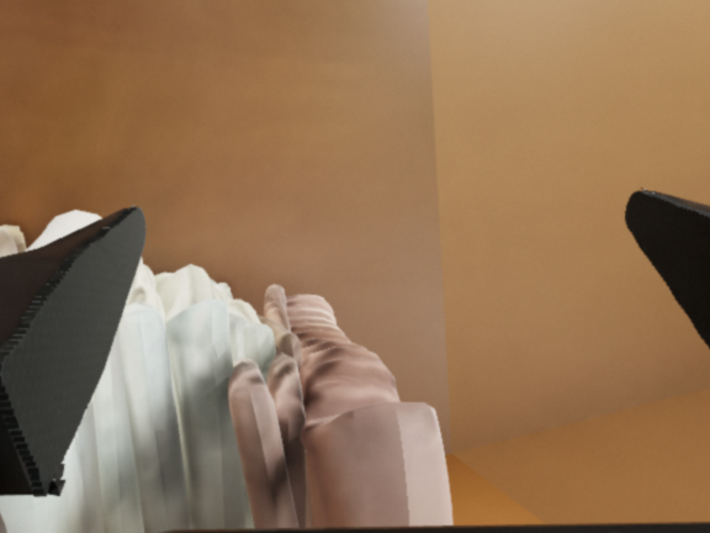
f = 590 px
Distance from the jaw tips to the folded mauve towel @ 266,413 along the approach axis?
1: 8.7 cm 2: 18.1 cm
1
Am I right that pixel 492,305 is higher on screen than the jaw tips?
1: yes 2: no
2
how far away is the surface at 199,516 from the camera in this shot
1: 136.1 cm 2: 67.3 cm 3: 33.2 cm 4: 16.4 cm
3
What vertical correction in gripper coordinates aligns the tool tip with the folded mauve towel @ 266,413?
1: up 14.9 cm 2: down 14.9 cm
2
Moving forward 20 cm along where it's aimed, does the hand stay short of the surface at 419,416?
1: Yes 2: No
2
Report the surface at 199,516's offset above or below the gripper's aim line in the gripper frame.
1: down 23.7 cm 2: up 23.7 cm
1
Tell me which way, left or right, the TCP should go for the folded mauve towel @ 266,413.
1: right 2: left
2
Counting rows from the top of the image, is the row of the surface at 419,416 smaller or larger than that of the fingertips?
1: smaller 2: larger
2
